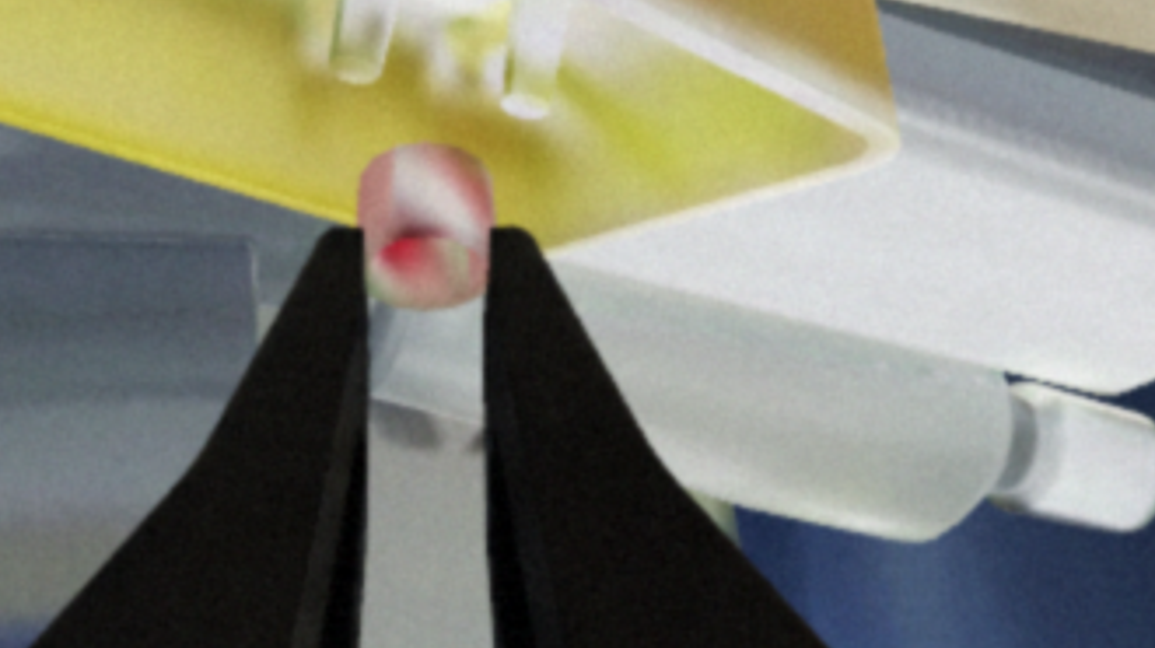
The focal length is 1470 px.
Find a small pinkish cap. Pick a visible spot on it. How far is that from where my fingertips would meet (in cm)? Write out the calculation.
Where the fingertips would meet: at (425, 278), depth ≈ 12.0 cm
Small pinkish cap: at (425, 183), depth ≈ 11.3 cm
Forward = object depth - fingertip depth = 11.3 - 12.0 = -0.7 cm
Right of the fingertips ≈ 0.0 cm
Down from the fingertips ≈ -0.8 cm
Distance = √(forward² + right² + down²) = √((-0.7)² + 0.0² + (-0.8)²) = 1.1 cm
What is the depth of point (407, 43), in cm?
16.2
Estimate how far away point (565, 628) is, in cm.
7.1
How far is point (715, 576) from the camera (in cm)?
7.4
